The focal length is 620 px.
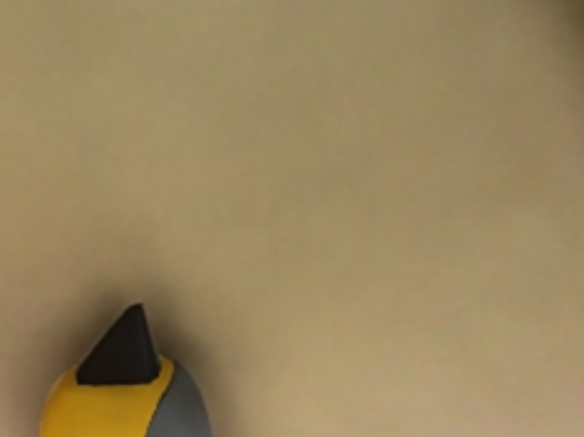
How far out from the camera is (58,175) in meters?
0.112

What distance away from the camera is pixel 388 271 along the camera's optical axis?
12.0 centimetres

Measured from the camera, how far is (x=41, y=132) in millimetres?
108

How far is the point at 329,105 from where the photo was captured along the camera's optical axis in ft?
0.342

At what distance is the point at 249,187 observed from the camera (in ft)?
0.368

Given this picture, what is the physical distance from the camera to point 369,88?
0.103m

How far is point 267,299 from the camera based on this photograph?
0.124 m

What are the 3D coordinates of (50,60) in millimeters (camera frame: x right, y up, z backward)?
(-39, 27, -102)

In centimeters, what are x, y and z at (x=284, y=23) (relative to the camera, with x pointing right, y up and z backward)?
(-0.1, 3.2, -9.8)

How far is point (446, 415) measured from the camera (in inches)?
5.40

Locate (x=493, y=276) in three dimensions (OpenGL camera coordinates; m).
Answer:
(0.039, -0.010, -0.120)

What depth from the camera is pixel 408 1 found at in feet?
0.313
